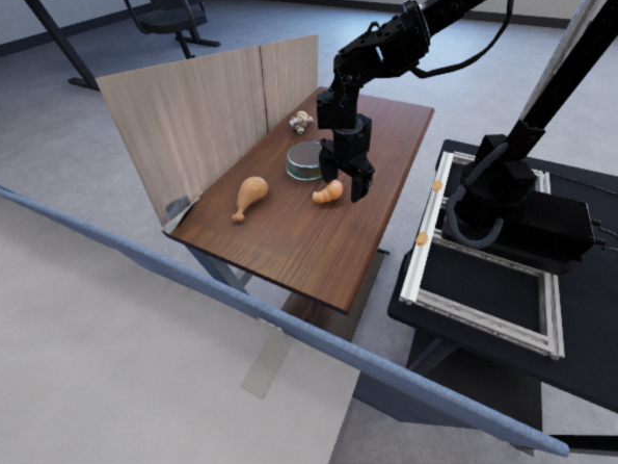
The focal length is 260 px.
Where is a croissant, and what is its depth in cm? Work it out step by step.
Position in the image: (334, 185)
Edge pixels: (312, 200), (342, 185)
Span in pixels = sqrt((342 - 312)^2 + (200 - 185)^2) = 34 px
True span: about 6.1 cm
Depth = focal length * true span / span in pixels = 260 * 6.1 / 34 = 46.6 cm
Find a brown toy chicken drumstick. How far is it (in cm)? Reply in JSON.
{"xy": [254, 184], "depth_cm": 46.2}
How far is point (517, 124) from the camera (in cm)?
34.3
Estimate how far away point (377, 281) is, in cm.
114.8
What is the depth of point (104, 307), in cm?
34.5
